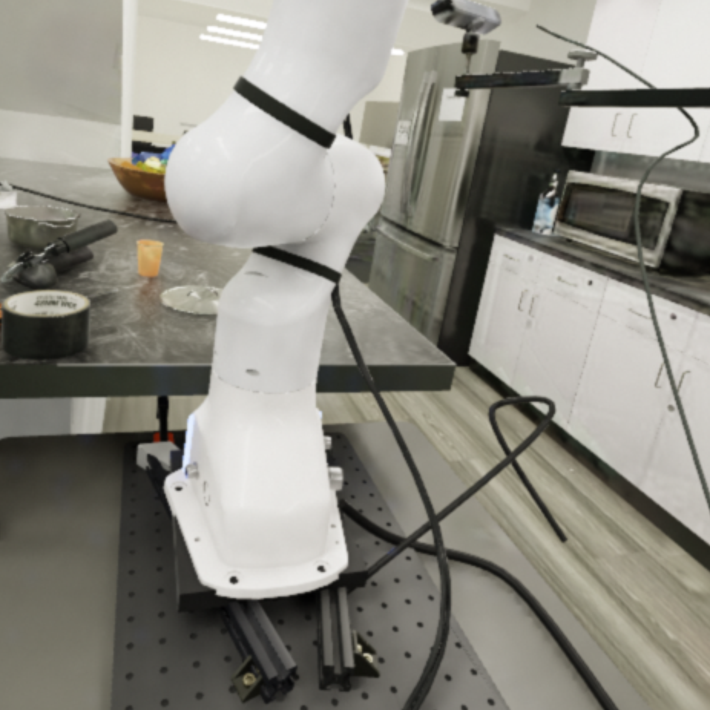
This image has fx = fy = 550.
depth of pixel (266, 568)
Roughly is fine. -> about 52 cm
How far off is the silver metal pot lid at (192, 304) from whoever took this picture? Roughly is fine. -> about 76 cm
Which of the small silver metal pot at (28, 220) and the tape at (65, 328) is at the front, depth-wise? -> the tape
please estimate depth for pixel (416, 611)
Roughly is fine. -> about 57 cm
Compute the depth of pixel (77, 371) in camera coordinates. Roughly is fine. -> about 57 cm
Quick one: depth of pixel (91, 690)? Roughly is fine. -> about 46 cm
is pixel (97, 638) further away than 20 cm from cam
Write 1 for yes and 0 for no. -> 1
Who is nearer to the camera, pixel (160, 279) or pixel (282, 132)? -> pixel (282, 132)
